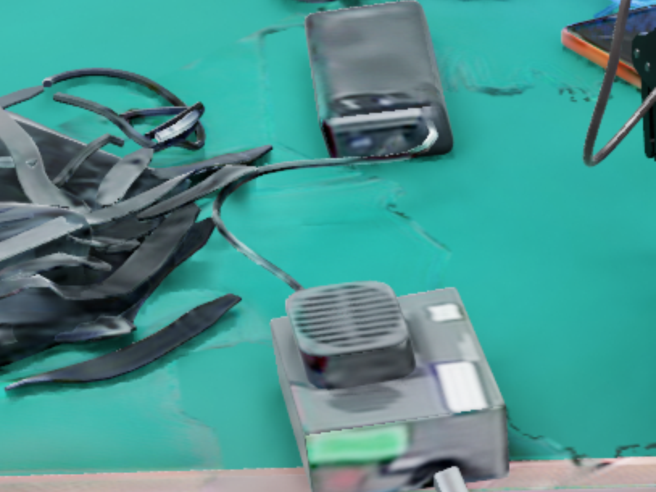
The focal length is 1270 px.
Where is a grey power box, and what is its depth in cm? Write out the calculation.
Pixel: (374, 371)
Endpoints: (373, 281), (408, 490)
Size in pixels = √((408 - 373)² + (490 - 281)²) = 212 px
True size ≈ 7.8 cm
Distance = focal length × true size / size in pixels = 1270 × 7.8 / 212 = 46.7 cm
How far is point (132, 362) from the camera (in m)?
0.512
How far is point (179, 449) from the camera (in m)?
0.472
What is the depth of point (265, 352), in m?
0.518
